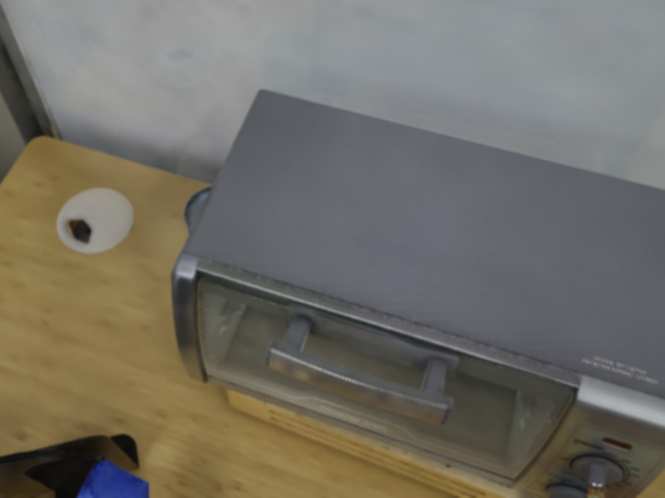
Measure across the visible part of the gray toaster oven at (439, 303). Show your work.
Actual span: about 27.3 cm
Opposite edges: (401, 449), (481, 143)
Span in pixels = sqrt((481 - 401)^2 + (449 - 143)^2) = 316 px
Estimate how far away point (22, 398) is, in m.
0.74
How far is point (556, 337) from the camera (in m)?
0.51
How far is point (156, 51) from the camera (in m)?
0.78
